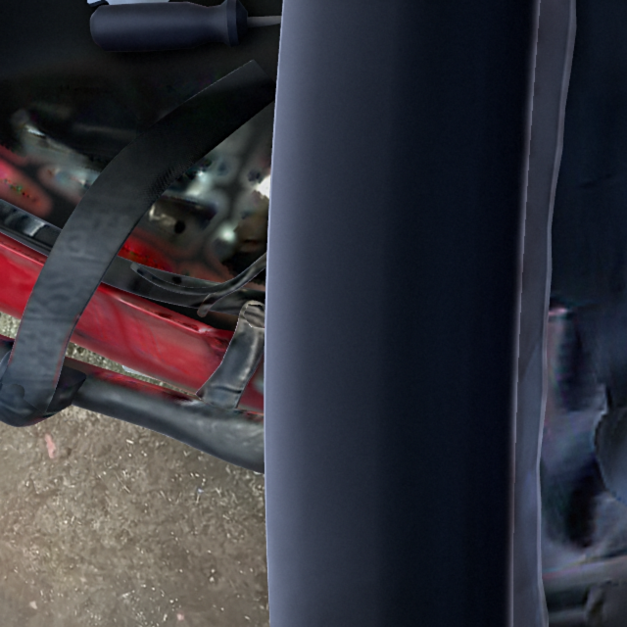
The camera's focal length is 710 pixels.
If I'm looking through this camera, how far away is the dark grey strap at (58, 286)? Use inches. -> 10.9in
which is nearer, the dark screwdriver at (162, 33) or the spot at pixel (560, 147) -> the spot at pixel (560, 147)
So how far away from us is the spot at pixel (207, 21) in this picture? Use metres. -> 0.322m
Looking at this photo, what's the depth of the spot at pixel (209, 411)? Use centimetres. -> 30.5cm
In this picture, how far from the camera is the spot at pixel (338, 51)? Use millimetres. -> 93mm
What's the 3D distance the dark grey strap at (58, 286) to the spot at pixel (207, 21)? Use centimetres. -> 13.9cm
